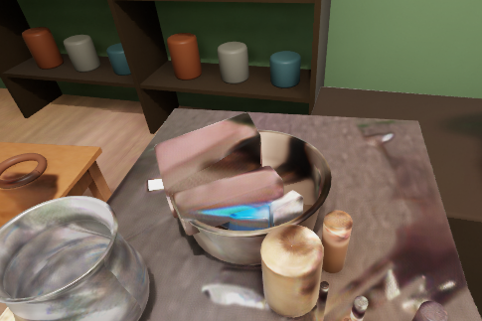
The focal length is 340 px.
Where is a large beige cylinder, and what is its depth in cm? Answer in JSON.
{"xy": [293, 280], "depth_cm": 29.6}
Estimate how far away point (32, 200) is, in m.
1.190
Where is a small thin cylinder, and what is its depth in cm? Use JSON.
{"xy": [323, 290], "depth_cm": 29.3}
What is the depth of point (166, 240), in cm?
43.3
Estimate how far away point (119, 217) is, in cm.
46.9
